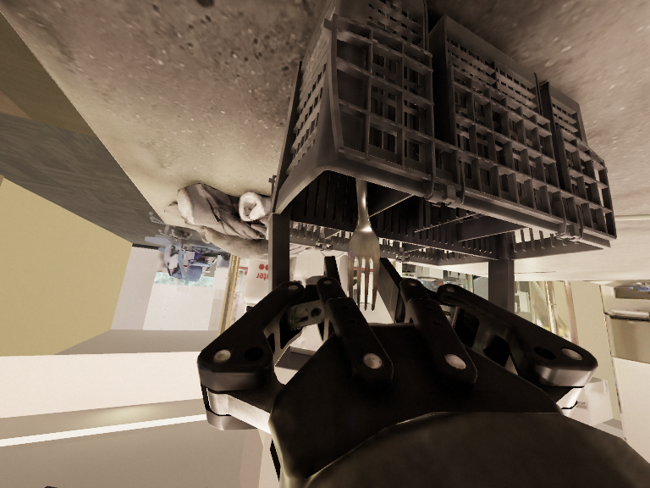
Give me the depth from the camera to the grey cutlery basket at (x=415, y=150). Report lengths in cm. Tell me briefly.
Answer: Around 11.6 centimeters.
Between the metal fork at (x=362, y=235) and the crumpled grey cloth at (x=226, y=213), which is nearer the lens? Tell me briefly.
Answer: The metal fork is closer to the camera.
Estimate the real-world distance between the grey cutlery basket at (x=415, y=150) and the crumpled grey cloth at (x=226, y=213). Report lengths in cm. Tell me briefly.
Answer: Somewhere around 37.7 centimeters.
